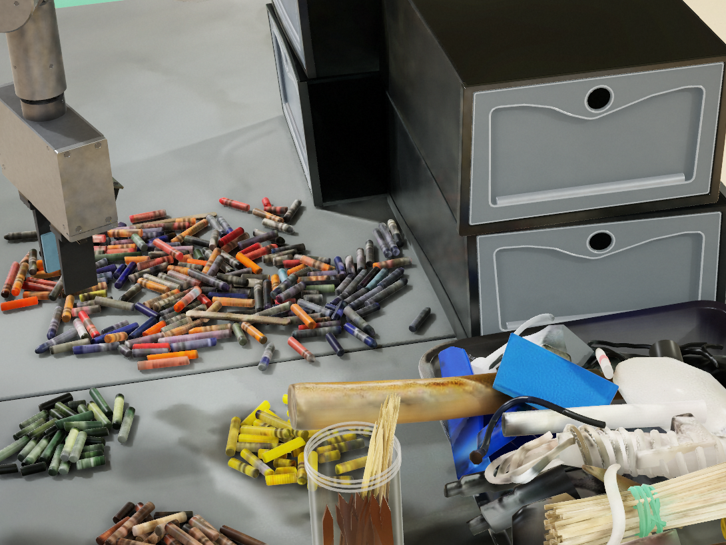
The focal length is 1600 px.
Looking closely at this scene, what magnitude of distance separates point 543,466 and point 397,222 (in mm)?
542

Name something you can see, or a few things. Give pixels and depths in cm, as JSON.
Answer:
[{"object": "black storage box", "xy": [499, 118], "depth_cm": 132.3}]

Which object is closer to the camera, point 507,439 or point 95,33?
point 507,439

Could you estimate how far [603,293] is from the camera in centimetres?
143.1

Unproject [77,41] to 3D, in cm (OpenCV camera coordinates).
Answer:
(-38.2, -30.9, 214.6)

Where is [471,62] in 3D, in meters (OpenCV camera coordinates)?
(0.091, -0.175, 1.335)

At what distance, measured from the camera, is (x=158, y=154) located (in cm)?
185.2

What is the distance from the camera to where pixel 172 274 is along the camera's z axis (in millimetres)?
1609

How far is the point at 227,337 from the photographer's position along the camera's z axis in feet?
4.971

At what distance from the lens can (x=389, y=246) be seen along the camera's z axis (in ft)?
5.377

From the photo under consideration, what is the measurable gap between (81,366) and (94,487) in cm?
18.1

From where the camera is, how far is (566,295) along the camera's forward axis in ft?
4.674

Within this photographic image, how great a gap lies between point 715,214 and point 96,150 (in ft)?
1.768

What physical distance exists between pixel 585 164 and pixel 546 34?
119mm

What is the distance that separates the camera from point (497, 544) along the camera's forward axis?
1.190m

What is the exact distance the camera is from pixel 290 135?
1.868 metres

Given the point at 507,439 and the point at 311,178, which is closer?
the point at 507,439

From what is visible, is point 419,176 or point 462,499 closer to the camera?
point 462,499
